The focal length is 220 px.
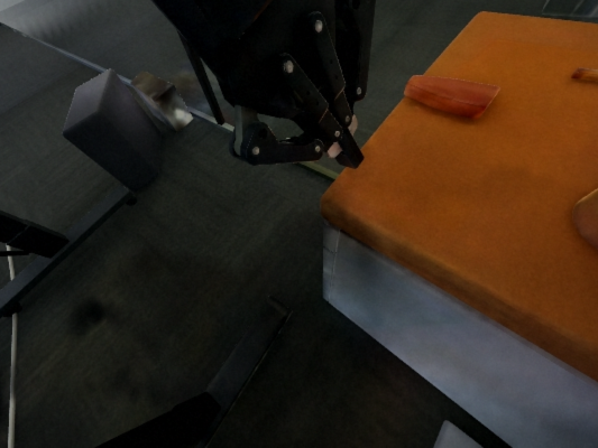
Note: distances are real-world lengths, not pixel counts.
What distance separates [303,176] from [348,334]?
1.911 feet

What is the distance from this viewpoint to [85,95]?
752 millimetres

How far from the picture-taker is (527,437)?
355 mm

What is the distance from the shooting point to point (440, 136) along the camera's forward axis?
0.763ft

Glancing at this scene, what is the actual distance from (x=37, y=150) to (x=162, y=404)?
1593mm

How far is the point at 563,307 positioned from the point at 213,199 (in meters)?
0.91

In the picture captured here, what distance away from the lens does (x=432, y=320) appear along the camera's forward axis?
10.01 inches

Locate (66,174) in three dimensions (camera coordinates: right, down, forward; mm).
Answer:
(-1206, -257, 1047)

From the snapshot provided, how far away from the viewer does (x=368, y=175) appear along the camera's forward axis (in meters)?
0.22

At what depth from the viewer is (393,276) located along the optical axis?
0.761 ft

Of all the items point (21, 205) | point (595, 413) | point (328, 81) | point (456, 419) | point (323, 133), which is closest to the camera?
point (328, 81)

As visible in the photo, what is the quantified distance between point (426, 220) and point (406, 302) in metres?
0.12

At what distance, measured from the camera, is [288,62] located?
11.1 cm

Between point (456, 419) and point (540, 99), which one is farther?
point (456, 419)

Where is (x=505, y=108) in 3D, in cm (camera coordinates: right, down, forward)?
(20.8, -11.8, 24.2)

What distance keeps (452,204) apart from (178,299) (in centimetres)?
77.8

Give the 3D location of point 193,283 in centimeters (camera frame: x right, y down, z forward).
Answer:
(-36.4, 20.4, 72.1)

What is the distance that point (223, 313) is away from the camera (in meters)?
0.67

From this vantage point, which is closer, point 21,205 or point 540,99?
point 540,99

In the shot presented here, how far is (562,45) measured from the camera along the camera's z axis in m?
0.28

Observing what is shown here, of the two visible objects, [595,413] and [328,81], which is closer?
[328,81]

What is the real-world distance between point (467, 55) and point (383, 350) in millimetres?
622

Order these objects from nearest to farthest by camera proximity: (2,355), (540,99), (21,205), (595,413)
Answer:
1. (595,413)
2. (540,99)
3. (2,355)
4. (21,205)
